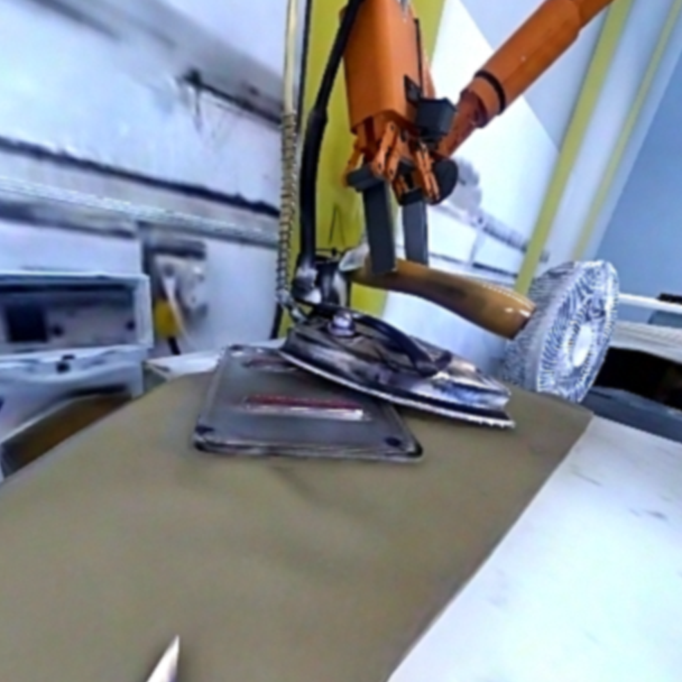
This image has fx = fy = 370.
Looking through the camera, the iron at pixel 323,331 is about 35 centimetres away.
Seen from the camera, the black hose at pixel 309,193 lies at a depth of 36 centimetres.
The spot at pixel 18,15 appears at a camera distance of 34 centimetres.
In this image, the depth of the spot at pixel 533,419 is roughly 36 centimetres.
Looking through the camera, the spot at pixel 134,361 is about 46 centimetres away.
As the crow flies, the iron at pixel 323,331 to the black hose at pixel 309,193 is 12 centimetres.
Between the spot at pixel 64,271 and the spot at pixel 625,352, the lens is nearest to the spot at pixel 64,271.
